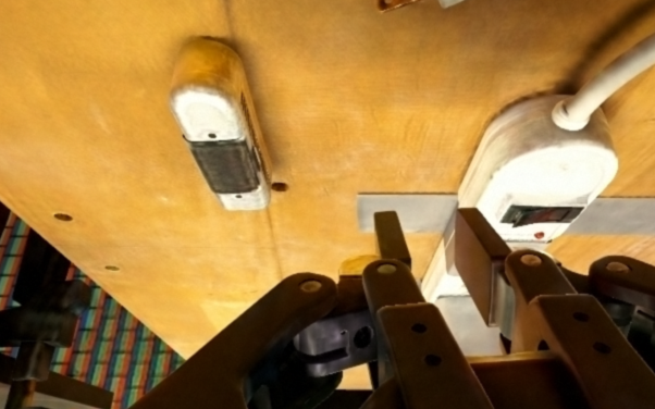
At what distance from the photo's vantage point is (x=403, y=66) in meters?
0.178

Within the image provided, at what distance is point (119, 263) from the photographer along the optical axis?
35.4cm

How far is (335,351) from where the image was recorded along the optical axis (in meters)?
0.118

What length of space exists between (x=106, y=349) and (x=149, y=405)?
3.522 feet

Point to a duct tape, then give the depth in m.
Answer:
(608, 219), 0.277 m

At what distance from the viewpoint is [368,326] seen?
0.119 m

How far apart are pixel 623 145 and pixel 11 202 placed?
313mm

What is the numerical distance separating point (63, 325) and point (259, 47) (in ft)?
0.954

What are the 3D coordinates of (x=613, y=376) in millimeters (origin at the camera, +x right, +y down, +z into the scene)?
(44, 27, 74)

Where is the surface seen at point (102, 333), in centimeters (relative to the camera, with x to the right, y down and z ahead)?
(-46.0, 26.4, 105.0)

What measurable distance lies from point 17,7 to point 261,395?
0.145m

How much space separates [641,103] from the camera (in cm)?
19.1

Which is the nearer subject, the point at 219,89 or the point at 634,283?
the point at 634,283

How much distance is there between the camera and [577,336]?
0.084 m

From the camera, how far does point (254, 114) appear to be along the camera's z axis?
7.71 inches

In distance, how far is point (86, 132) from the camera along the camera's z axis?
0.716ft

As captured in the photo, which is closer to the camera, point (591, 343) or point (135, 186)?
point (591, 343)

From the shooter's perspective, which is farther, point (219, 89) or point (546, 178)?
point (546, 178)
